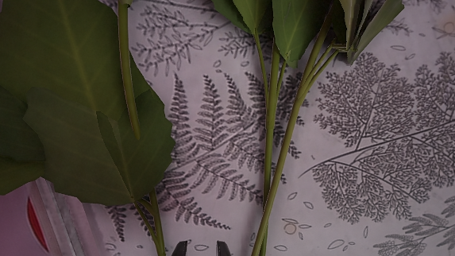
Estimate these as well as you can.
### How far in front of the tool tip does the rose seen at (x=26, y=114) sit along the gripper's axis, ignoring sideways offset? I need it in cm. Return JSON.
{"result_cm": 4.0}

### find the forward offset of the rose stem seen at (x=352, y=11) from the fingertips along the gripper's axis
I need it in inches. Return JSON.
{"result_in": 2.3}

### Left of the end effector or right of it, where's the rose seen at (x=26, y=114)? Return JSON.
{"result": "left"}

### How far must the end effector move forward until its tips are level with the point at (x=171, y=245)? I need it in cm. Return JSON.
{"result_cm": 2.4}

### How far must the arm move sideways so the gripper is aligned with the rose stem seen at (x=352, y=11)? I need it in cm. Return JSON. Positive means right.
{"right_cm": 7.6}

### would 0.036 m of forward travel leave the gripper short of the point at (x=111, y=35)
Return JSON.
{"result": true}

